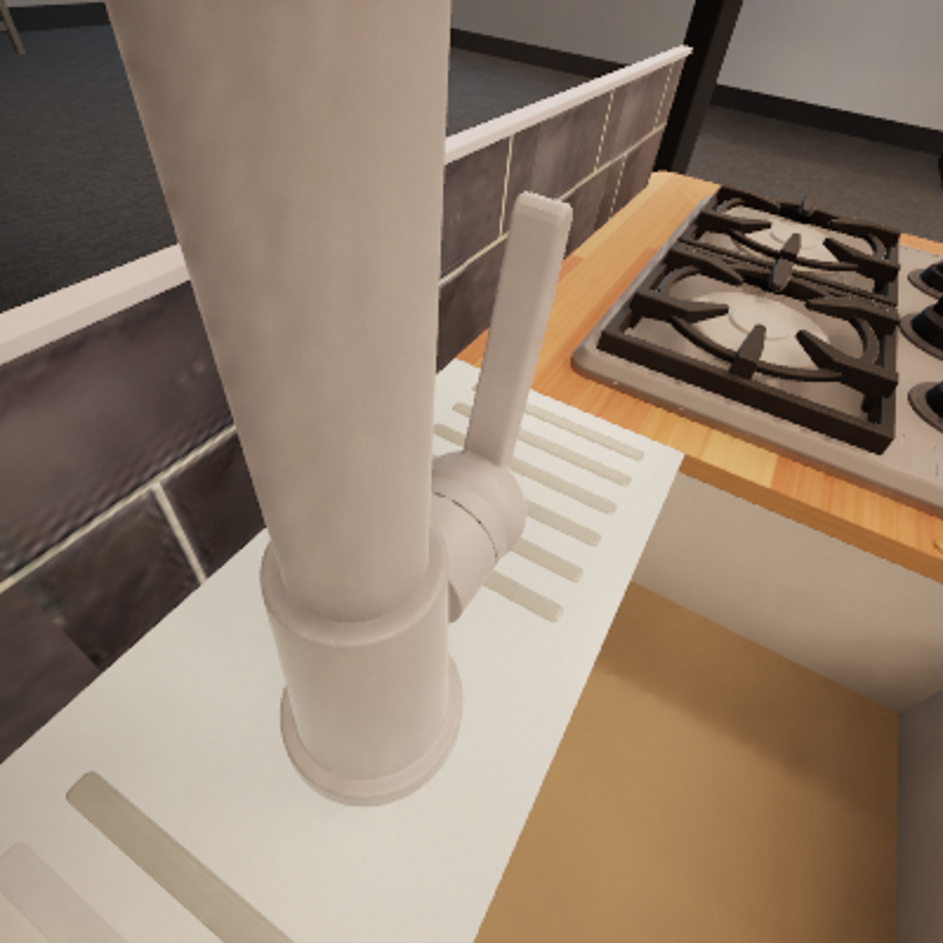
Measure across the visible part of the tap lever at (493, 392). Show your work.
True size ≈ 7.3 cm
Endpoints: (474, 518), (525, 191)
Size in the image = √((525 - 474)² + (518 - 191)²) = 331 px
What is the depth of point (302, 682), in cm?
10.4
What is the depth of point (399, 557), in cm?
8.4
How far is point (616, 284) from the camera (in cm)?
34.5
